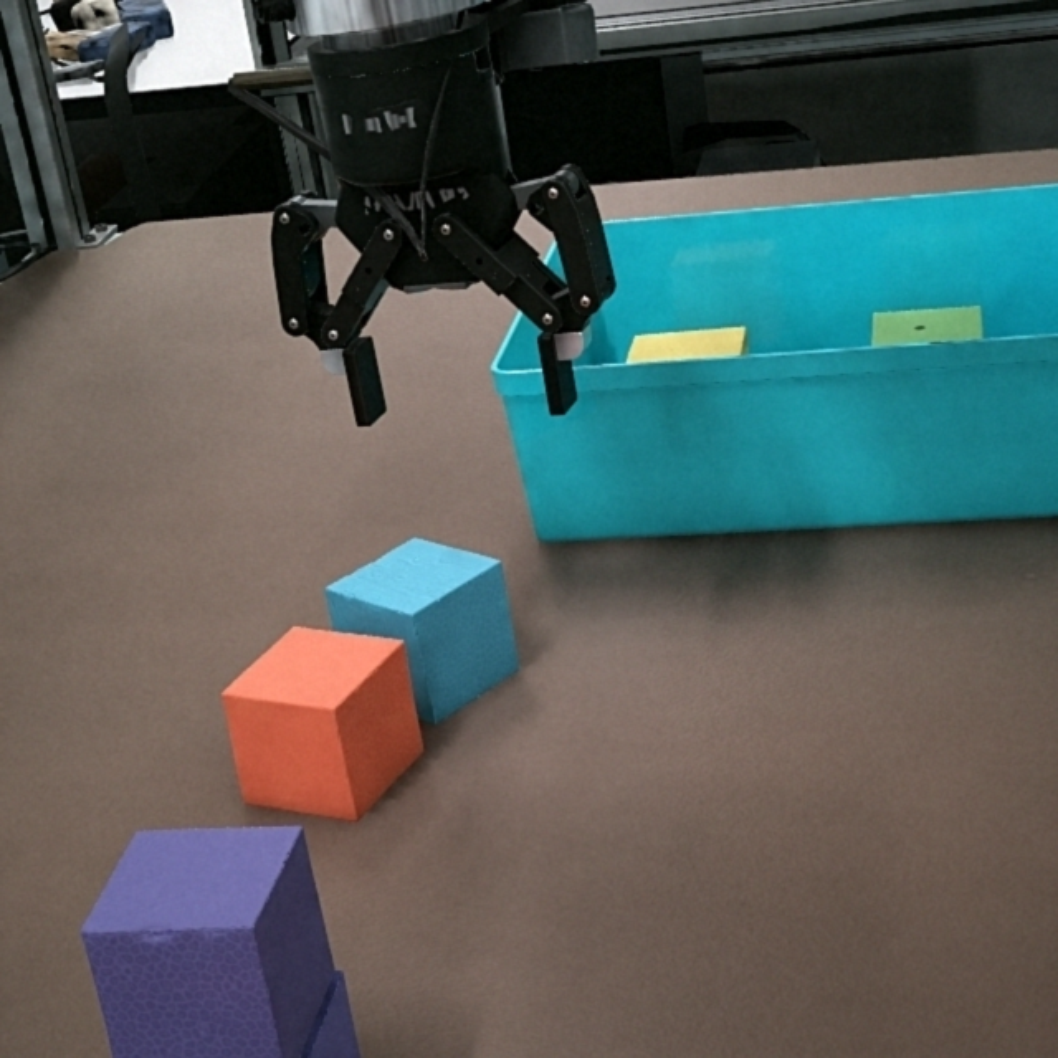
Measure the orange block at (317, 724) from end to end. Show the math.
Actual size ≈ 8.3 cm
Edge pixels: (231, 740), (414, 708)
Size in pixels = √((414 - 231)² + (740 - 708)²) = 186 px
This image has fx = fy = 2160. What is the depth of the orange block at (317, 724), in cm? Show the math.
Depth = focal length · actual size / size in pixels = 2160 · 8.3 / 186 = 96.4 cm
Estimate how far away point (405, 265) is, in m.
0.94
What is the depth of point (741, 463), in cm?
111.6
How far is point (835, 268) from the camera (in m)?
1.30
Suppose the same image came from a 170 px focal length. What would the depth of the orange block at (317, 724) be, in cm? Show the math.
Depth = focal length · actual size / size in pixels = 170 · 8.3 / 186 = 7.6 cm
